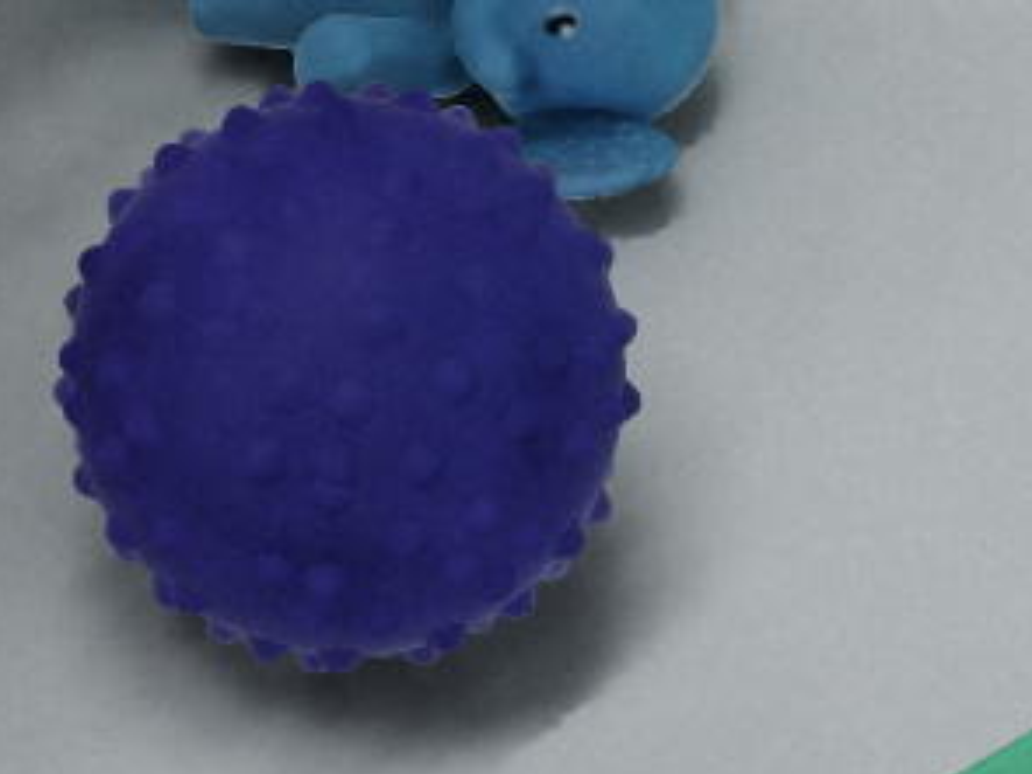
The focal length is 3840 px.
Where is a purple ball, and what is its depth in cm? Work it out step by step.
Position in the image: (414, 341)
Edges: (101, 506), (608, 241)
Span in pixels = √((608 - 101)² + (506 - 241)²) = 572 px
Physical span ≈ 8.2 cm
Distance from the camera = focal length × physical span / span in pixels = 3840 × 8.2 / 572 = 55.0 cm
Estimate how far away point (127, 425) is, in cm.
53.7
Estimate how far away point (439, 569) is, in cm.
54.1
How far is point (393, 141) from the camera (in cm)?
54.1
